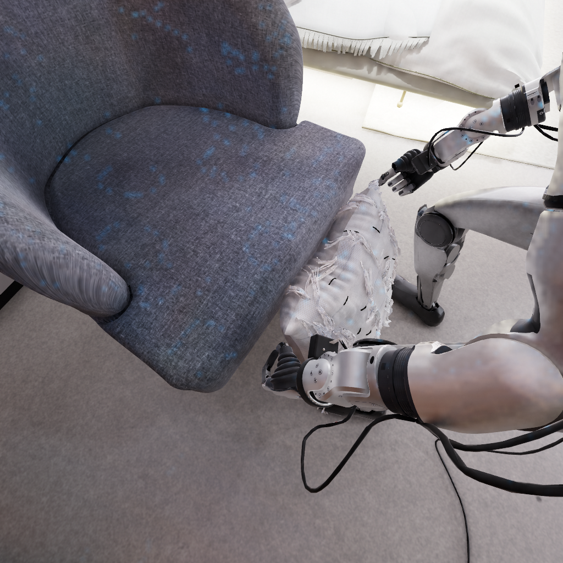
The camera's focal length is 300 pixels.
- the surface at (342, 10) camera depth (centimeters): 118.6
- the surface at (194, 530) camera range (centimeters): 67.9
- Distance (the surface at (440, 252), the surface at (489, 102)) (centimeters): 92.4
